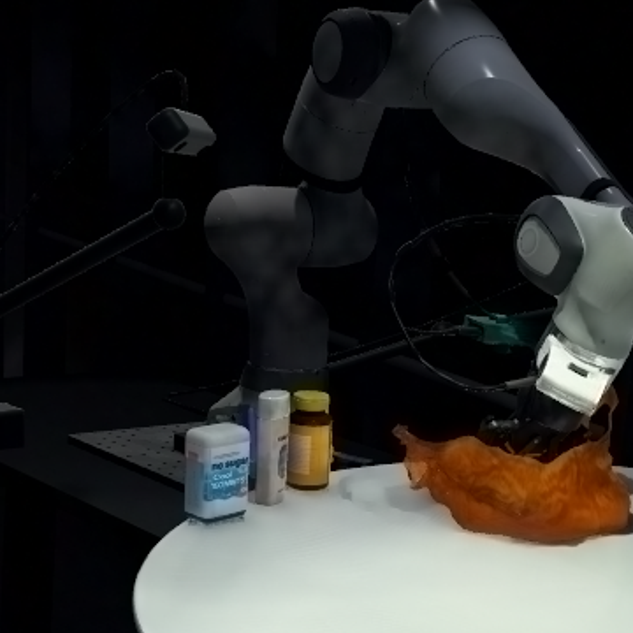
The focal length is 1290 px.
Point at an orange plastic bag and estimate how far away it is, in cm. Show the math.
Pixel: (528, 487)
Endpoints: (429, 492), (611, 459)
Size in pixels = sqrt((611 - 429)^2 + (492 - 459)^2) = 185 px
True size ≈ 20.1 cm
Distance = focal length * true size / size in pixels = 1290 * 20.1 / 185 = 140.2 cm
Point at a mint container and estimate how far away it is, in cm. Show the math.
Pixel: (215, 454)
Endpoints: (217, 424), (217, 522)
Size in pixels = 522 - 424 = 98 px
True size ≈ 10.0 cm
Distance = focal length * true size / size in pixels = 1290 * 10.0 / 98 = 131.6 cm
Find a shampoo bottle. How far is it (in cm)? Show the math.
Pixel: (269, 475)
Endpoints: (270, 506), (273, 420)
Size in pixels = sqrt((273 - 270)^2 + (506 - 420)^2) = 86 px
True size ≈ 9.4 cm
Distance = focal length * true size / size in pixels = 1290 * 9.4 / 86 = 141.0 cm
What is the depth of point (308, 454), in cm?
144.1
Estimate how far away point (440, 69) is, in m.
1.419
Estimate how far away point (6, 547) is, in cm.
231.7
